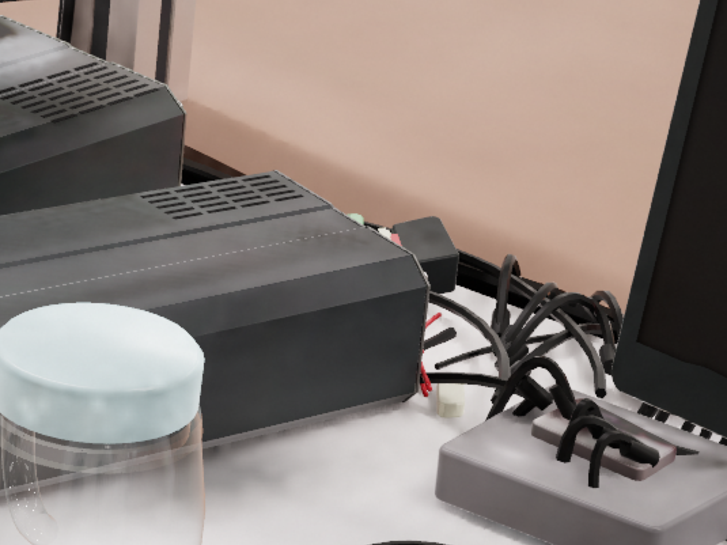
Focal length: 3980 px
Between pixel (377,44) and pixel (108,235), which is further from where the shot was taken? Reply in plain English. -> Pixel (377,44) is deeper.
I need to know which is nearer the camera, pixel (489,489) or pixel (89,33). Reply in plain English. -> Pixel (489,489) is closer.
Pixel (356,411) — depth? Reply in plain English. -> It's about 1.43 m away.
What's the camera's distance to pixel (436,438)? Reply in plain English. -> The depth is 1.42 m.
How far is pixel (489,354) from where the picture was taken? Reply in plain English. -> About 1.49 m from the camera.
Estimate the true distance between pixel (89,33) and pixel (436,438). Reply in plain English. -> ~0.32 m
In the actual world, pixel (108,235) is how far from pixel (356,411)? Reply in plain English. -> Roughly 0.11 m.
